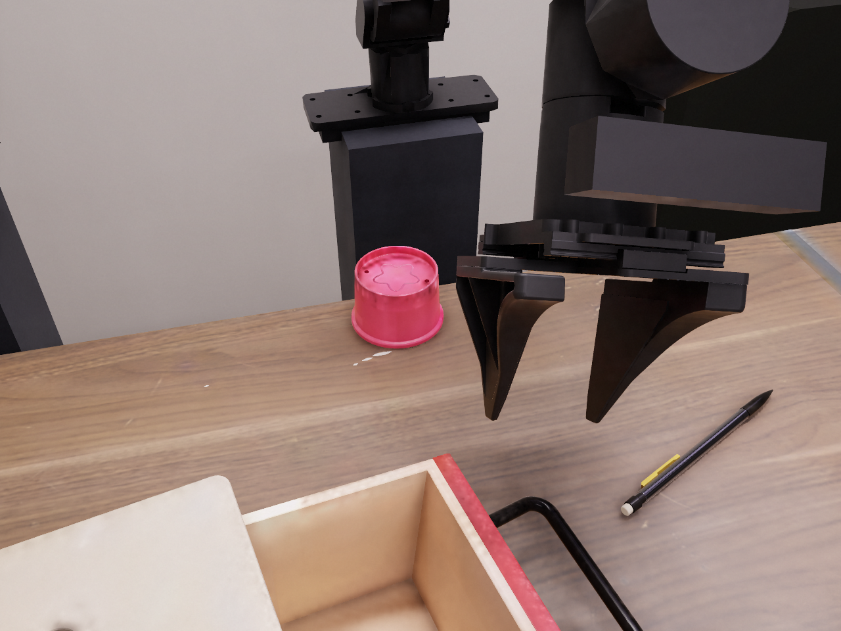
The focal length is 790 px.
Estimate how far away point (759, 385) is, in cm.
53.1
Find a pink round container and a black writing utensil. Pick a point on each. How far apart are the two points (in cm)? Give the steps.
Pink round container: pixel (388, 273), depth ≈ 56.1 cm
Black writing utensil: pixel (673, 467), depth ≈ 46.9 cm
Offset in the image plane ≈ 21.0 cm
Depth offset = 56.1 − 46.9 = 9.2 cm
Total distance = √(offset in the image plane² + depth offset²) = √(21.0² + 9.2²) = 22.9 cm
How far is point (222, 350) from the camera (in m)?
0.558
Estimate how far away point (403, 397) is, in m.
0.522
